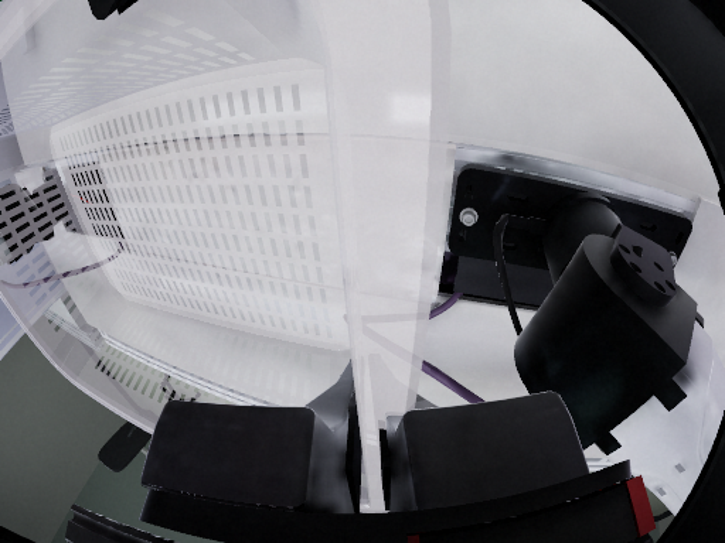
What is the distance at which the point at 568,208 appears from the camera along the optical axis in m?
0.190

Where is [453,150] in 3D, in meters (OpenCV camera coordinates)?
(0.061, -0.081, 0.207)

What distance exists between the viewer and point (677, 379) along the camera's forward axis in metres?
0.078

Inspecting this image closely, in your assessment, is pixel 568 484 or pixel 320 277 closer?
pixel 568 484

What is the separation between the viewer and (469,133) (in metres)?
0.207

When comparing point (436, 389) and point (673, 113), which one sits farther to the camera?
point (436, 389)

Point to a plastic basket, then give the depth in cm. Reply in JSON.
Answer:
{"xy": [381, 109], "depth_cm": 3.3}

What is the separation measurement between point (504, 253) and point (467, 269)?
0.035 meters

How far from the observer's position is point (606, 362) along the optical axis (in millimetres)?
101

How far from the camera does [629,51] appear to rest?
133 mm

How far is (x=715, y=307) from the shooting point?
0.191 m

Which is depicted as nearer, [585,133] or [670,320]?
[670,320]

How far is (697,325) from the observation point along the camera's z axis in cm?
9.4

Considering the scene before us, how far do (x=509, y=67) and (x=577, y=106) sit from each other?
53 millimetres

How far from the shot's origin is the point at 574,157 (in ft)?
0.627

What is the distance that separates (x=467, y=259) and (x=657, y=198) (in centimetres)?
16.8

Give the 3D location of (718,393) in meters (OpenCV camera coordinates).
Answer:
(0.139, 0.048, 0.070)

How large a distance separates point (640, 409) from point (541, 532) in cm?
11.7
